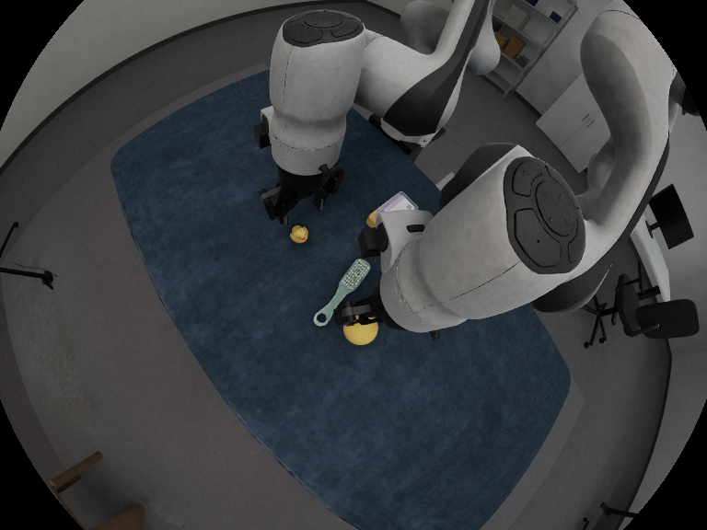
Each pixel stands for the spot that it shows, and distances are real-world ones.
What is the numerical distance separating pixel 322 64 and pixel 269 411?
0.518m

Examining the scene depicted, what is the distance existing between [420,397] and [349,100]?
52.8 centimetres

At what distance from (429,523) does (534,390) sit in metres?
0.444

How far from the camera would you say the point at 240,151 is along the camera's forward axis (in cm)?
58.2

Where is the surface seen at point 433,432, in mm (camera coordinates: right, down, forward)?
(171, 358, 462)

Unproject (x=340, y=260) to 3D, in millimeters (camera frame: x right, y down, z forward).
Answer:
(-28, -9, 543)

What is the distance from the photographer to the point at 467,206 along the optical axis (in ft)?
0.428

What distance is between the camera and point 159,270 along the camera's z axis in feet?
1.474

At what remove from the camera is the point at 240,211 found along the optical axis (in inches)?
20.92

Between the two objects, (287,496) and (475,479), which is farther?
(287,496)

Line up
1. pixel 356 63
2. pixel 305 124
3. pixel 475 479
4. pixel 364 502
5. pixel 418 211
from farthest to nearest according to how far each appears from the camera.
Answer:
pixel 475 479
pixel 364 502
pixel 418 211
pixel 305 124
pixel 356 63

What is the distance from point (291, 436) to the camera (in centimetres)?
40.8

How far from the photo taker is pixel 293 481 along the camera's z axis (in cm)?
92.4

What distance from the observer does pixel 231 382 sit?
0.419 metres

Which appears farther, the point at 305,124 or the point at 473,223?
the point at 305,124

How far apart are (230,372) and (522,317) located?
0.720 meters

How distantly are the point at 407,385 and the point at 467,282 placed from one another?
42.4 cm

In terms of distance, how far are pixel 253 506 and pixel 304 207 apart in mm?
1403

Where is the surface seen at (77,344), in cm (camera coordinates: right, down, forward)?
(-157.9, 45.6, 83.4)

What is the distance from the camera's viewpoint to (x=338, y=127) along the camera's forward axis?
248 mm

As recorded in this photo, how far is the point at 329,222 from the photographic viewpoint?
1.861ft

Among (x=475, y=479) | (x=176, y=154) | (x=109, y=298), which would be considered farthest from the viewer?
(x=109, y=298)

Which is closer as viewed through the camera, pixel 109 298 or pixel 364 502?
pixel 364 502
